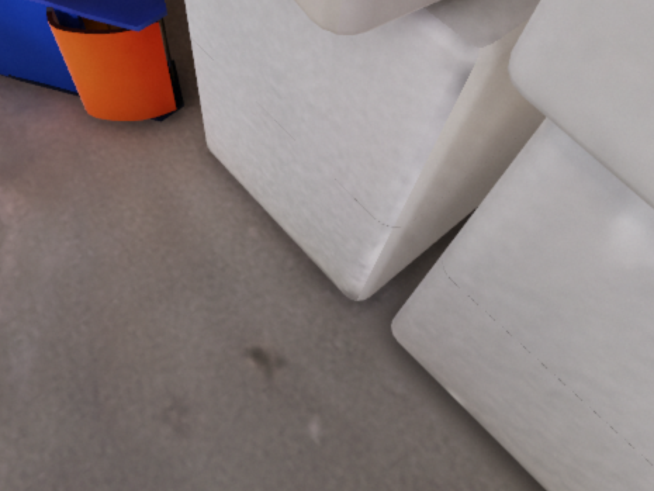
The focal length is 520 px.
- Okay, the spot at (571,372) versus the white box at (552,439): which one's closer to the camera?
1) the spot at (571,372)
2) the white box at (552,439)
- 1
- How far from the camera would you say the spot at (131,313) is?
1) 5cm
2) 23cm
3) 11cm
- 2
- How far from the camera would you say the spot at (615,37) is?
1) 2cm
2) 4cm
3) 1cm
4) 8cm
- 4
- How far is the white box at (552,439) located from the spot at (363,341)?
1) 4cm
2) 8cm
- 2
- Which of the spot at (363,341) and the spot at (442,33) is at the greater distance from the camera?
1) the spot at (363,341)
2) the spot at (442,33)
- 1
